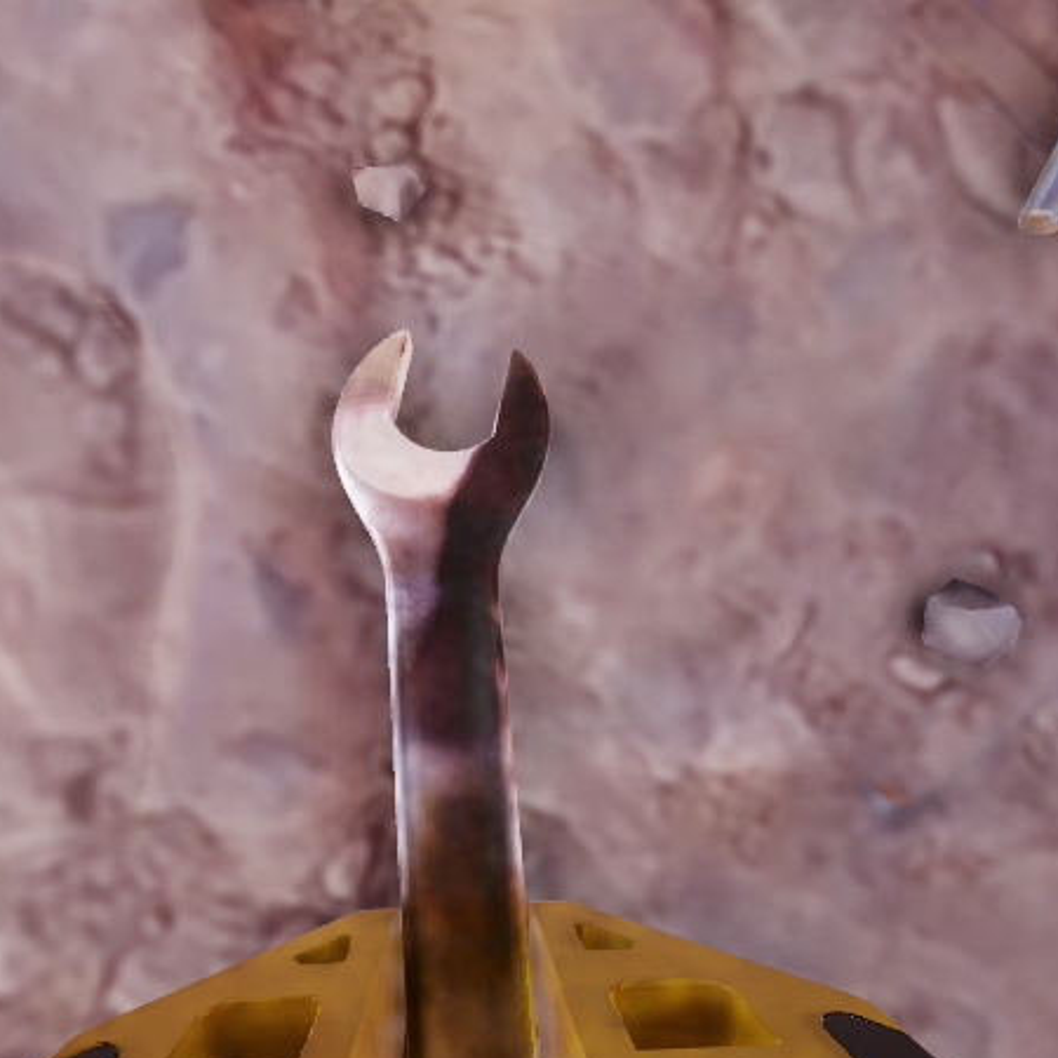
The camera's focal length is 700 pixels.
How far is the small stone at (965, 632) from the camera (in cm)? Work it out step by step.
Real size ≈ 1.1 cm
Edges: (954, 658), (986, 590)
Size in pixels = sqrt((986 - 954)^2 + (658 - 590)^2) = 75 px
Depth = focal length * real size / size in pixels = 700 * 1.1 / 75 = 10.3 cm
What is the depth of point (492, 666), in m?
0.089
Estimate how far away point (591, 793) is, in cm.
11.1
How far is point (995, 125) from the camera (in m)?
0.113
